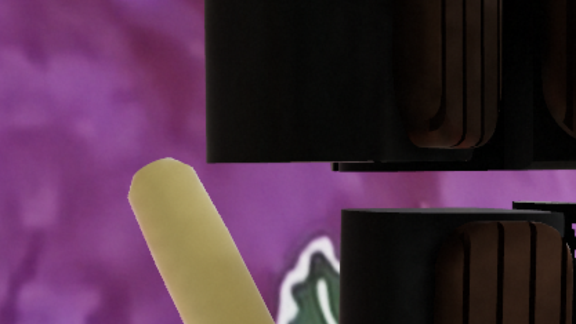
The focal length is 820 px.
### Find the depth of the tan brush at (205, 258).
a: 16.2 cm b: 9.8 cm
b

### Taking depth into account, what's the distance between the tan brush at (205, 258) and the spot at pixel (217, 295)?
0.5 cm

### Roughly how far is the spot at pixel (213, 2) from the spot at pixel (381, 87) in the actual scene?
1.1 cm

### Could you estimate how much farther the spot at pixel (399, 297) is from the camera than the spot at pixel (234, 26)?
a: 3.4 cm b: 1.7 cm c: 7.0 cm d: 14.5 cm
a

### how far past the spot at pixel (213, 2) is the spot at pixel (217, 295), depth-wise
a: 9.2 cm b: 5.0 cm c: 2.7 cm
b

### Guess how far the spot at pixel (509, 241) is from the lens.
a: 8.2 cm b: 4.9 cm
a

### What's the camera's distance to the spot at pixel (381, 87)?
a: 9.2 cm b: 4.6 cm c: 6.5 cm
b

### What is the depth value of the spot at pixel (184, 201)?
a: 4.7 cm b: 10.0 cm
b

